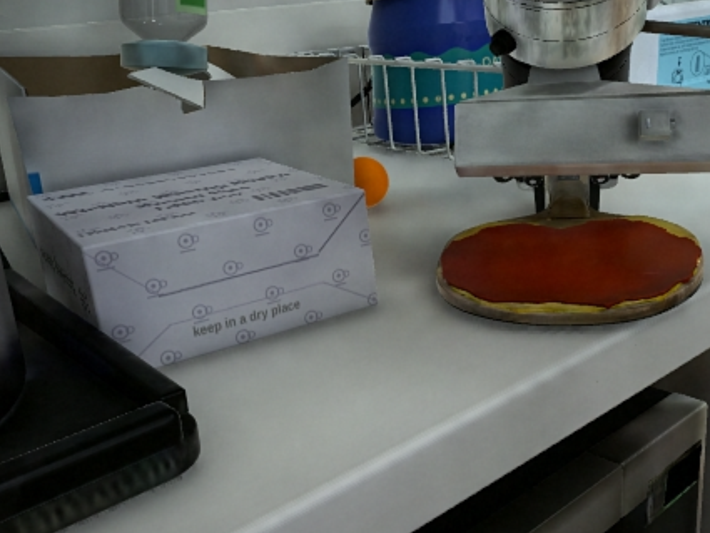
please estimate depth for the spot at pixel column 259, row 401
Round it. Roughly 0.39 m
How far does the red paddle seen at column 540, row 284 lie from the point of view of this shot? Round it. Roughly 0.46 m
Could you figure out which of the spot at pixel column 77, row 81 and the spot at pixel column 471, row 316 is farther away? The spot at pixel column 77, row 81
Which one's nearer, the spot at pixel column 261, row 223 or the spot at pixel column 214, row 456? The spot at pixel column 214, row 456
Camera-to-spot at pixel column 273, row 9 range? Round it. Roughly 0.98 m
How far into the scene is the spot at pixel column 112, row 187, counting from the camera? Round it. Roughly 0.52 m
